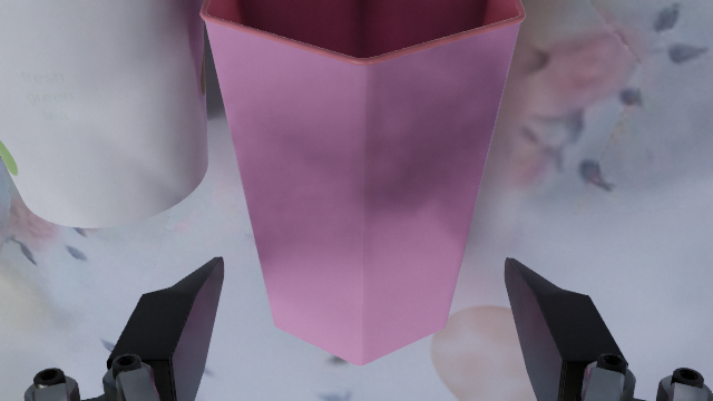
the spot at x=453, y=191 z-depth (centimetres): 16.8
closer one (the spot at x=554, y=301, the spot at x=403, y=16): spot at x=554, y=301
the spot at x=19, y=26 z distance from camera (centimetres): 14.7
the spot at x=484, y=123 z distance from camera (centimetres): 15.8
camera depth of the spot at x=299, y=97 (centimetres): 14.4
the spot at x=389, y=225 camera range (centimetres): 16.4
